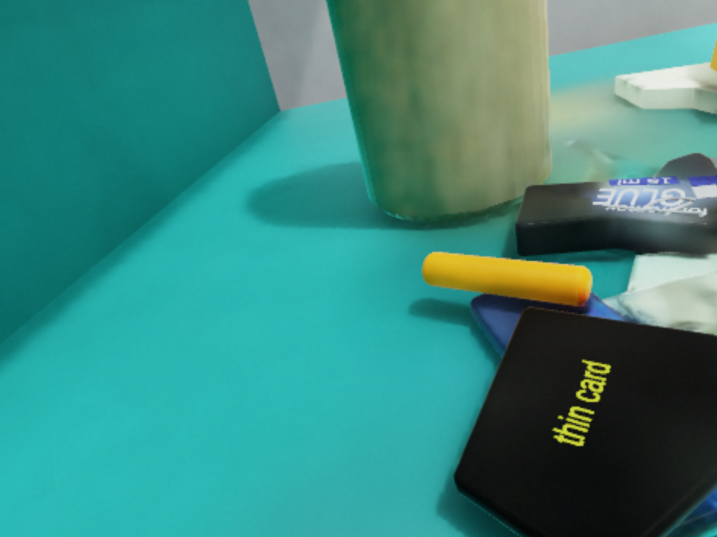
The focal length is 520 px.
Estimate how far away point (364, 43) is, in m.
0.21
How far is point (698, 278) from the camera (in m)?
0.16
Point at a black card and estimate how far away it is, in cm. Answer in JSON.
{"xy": [625, 457], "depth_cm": 10.8}
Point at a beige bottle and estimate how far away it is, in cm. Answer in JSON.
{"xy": [472, 87], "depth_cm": 21.1}
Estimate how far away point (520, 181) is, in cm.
23.8
